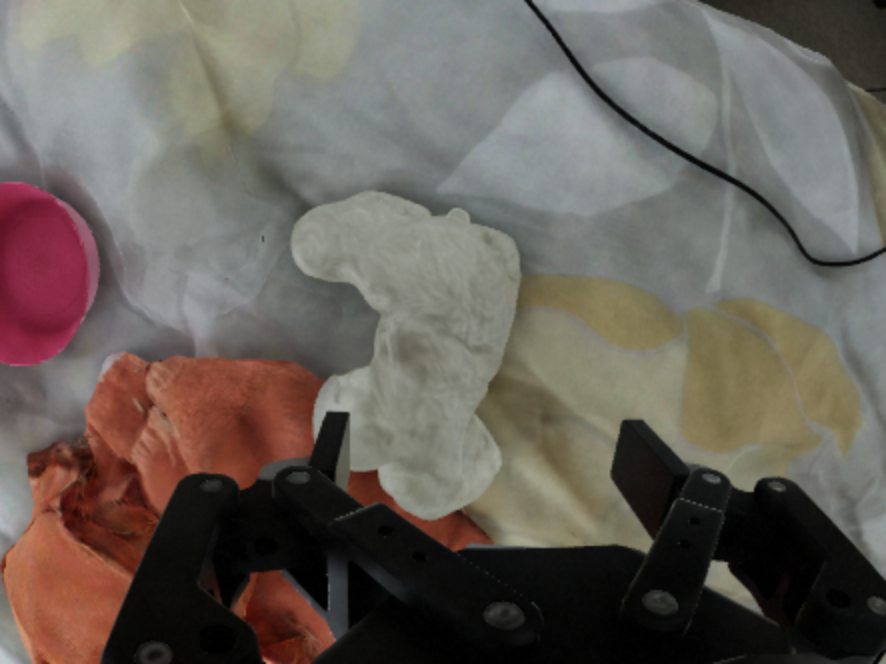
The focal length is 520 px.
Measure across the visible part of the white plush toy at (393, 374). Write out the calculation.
True span ≈ 15.3 cm
Opposite edges: (381, 485), (412, 202)
Apparent span = sqrt((412 - 381)^2 + (485 - 202)^2) = 285 px
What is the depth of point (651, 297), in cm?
29.3
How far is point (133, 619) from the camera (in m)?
0.064
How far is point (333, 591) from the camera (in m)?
0.094
